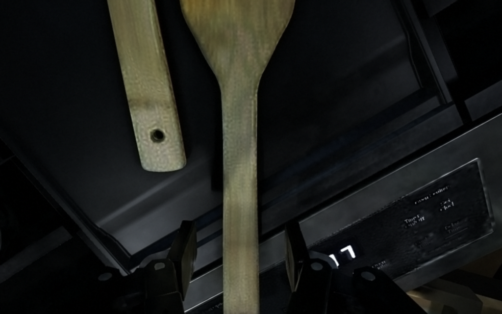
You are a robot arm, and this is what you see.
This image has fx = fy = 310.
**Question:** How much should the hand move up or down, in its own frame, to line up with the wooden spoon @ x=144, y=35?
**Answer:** For the arm to point straight at the wooden spoon @ x=144, y=35, its up/down shift in the tool frame is 10.5 centimetres up.

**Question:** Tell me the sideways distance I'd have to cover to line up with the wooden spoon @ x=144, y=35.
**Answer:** Roughly 4.9 centimetres to the left for the wooden spoon @ x=144, y=35.

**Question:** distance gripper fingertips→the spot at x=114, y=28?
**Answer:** approx 12.7 centimetres

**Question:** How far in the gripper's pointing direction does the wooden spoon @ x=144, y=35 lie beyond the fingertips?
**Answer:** 1.5 centimetres ahead.

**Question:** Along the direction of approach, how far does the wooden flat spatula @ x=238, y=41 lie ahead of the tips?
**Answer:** Still 1.6 centimetres.

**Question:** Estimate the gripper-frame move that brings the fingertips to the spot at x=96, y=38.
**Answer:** In the end effector's own frame, reaching the spot at x=96, y=38 takes a move of 7.7 centimetres to the left, 10.5 centimetres up and 2.4 centimetres forward.

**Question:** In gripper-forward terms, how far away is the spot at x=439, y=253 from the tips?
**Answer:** Roughly 6.3 centimetres.

